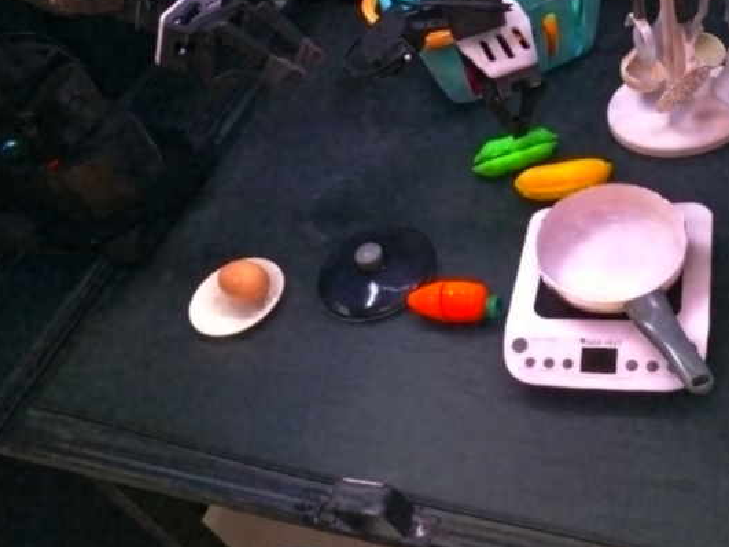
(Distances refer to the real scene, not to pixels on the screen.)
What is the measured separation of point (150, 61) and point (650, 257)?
0.847 m

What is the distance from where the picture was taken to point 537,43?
879mm

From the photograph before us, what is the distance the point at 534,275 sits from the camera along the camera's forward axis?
2.229ft

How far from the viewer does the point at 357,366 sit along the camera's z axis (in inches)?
28.42

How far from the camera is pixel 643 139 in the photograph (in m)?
0.781

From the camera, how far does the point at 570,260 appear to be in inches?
26.24

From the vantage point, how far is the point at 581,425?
2.002ft

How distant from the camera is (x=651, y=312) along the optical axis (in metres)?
0.588

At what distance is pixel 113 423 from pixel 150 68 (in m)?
0.629

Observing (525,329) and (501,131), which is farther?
(501,131)

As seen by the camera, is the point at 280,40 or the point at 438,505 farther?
the point at 280,40

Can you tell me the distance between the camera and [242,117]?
42.21 inches

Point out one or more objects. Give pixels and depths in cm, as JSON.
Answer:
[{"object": "skimmer", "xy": [691, 80], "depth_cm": 73.9}, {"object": "dark pot lid", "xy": [387, 275], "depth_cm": 76.5}]

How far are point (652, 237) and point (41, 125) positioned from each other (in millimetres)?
620

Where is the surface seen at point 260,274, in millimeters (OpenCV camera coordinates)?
(-99, 1, 791)

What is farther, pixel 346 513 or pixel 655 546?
pixel 346 513

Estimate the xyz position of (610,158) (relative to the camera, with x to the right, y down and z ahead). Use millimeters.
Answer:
(242, -113, 796)

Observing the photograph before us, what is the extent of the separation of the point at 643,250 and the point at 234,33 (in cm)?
38.2
